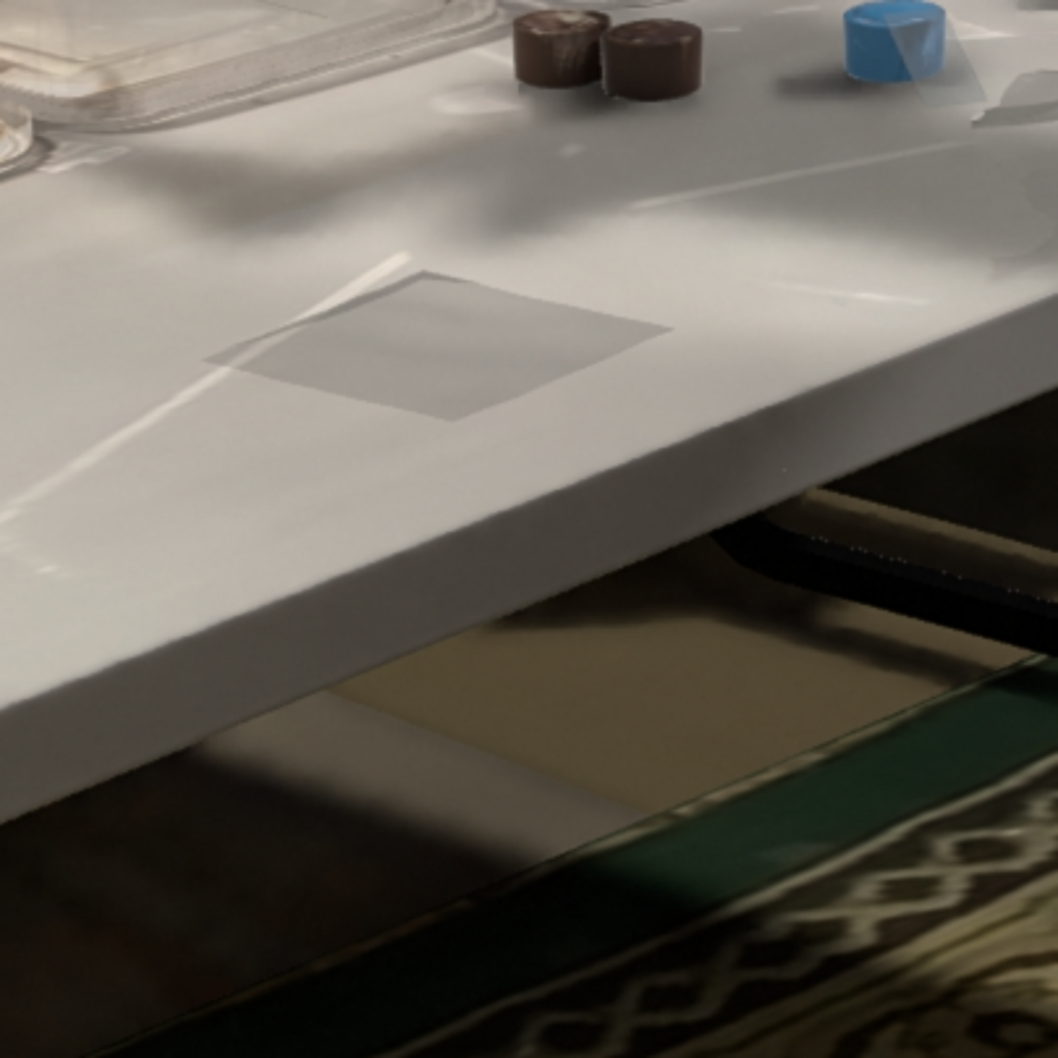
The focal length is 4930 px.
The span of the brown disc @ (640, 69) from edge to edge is 2.0 cm.
